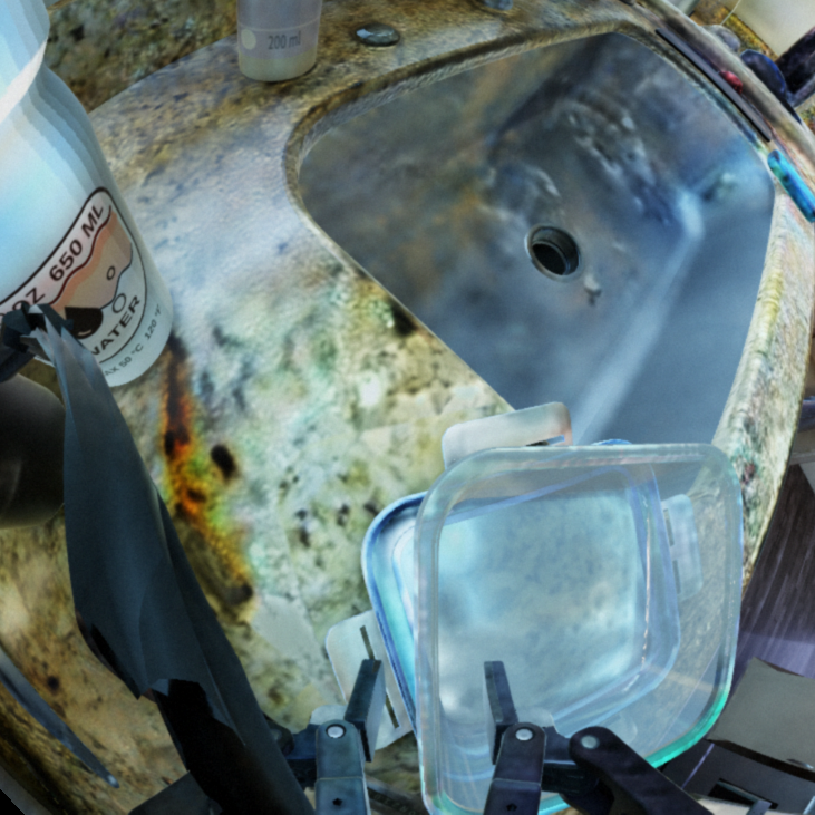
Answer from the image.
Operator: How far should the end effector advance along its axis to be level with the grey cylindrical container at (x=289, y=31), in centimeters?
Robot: 5.6
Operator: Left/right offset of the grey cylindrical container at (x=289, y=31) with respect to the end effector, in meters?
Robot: left 0.100
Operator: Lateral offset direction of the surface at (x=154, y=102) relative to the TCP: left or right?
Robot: left
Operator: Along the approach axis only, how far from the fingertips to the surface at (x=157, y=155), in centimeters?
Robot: 5.7
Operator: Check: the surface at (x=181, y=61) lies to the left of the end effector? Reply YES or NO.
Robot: YES
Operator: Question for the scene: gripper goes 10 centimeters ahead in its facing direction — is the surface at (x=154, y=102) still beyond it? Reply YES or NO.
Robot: NO
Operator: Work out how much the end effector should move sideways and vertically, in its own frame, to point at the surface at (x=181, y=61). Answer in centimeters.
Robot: left 20.8 / up 37.2
